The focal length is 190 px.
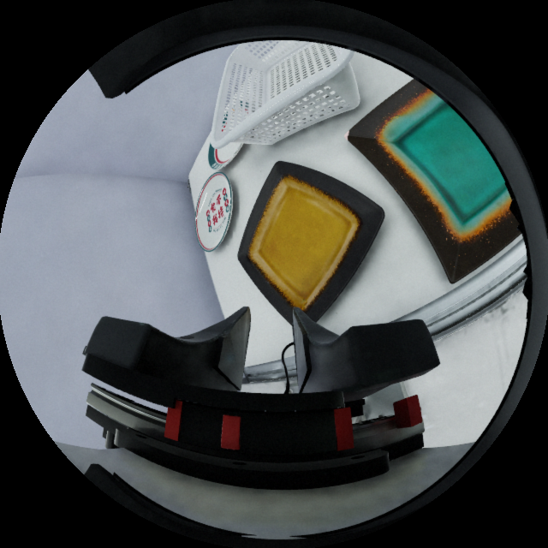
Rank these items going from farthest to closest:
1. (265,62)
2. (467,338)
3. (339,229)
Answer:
1. (265,62)
2. (339,229)
3. (467,338)

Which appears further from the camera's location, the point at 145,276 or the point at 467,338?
the point at 145,276

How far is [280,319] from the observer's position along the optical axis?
0.318 metres

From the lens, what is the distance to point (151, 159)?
49.3 centimetres

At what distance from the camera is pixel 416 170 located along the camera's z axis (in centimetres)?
14.2

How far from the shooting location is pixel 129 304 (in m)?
0.365

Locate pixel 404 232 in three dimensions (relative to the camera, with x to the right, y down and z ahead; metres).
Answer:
(0.143, -0.046, 0.172)

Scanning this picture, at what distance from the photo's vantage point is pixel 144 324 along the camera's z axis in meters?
0.036

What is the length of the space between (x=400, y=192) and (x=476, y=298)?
5.82 inches

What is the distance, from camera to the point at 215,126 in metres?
0.252

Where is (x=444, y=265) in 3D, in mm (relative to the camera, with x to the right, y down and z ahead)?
(157, -8, 126)

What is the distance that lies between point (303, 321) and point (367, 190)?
0.186m

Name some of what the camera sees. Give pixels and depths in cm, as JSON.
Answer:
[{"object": "white round plate", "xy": [214, 199], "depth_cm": 45.4}, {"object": "yellow brown square plate", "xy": [307, 263], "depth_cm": 26.3}, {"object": "white plastic basket", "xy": [334, 74], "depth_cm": 10.1}]

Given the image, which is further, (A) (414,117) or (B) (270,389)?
(B) (270,389)

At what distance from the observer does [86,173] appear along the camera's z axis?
366 mm

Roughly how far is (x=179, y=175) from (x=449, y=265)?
2.711 ft

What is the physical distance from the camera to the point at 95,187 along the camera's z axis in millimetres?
387

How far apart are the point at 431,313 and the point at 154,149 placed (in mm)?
810
